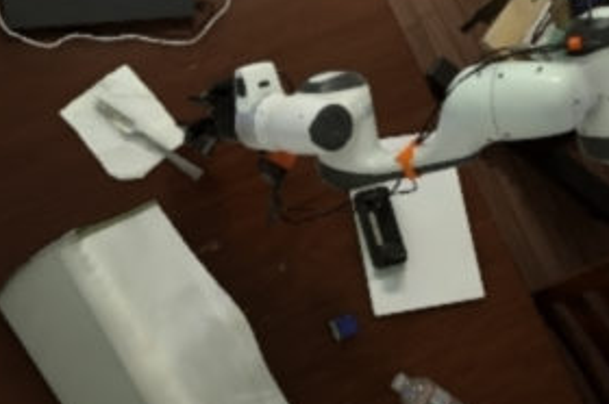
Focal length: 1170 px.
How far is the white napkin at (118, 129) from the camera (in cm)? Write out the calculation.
Physical size ~ 14.2 cm
Edge pixels: (92, 151), (156, 100)
Apparent size = sqrt((156 - 92)**2 + (151 - 100)**2) = 82 px
Depth = focal length * physical size / apparent size = 1170 * 14.2 / 82 = 202.6 cm
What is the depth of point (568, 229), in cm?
290.1
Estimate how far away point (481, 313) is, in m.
2.01
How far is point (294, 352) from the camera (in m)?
1.94
